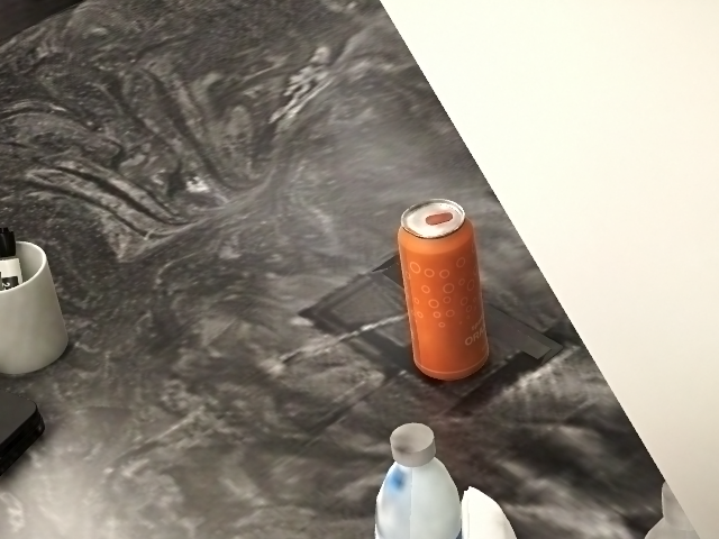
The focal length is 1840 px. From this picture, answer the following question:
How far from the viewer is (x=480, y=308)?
158.3 cm

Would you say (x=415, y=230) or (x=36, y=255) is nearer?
(x=415, y=230)

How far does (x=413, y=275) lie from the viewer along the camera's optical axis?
5.077 feet

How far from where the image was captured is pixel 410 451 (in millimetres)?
1234

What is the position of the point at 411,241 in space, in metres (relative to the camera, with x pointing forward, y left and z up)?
(1.532, -0.044, 0.023)

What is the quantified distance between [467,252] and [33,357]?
43.0 cm

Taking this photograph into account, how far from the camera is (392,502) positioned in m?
1.256

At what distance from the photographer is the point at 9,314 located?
1.658 m

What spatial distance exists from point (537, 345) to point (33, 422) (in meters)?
0.451

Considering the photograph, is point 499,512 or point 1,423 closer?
point 499,512

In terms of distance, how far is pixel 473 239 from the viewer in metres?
1.545

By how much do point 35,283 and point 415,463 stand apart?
546 millimetres

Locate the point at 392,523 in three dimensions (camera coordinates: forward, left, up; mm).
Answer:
(1260, -23, -174)

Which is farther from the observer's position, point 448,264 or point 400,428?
point 448,264

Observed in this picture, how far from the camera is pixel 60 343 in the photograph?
1709mm

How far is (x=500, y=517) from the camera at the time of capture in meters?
1.428

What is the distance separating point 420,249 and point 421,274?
0.96 inches
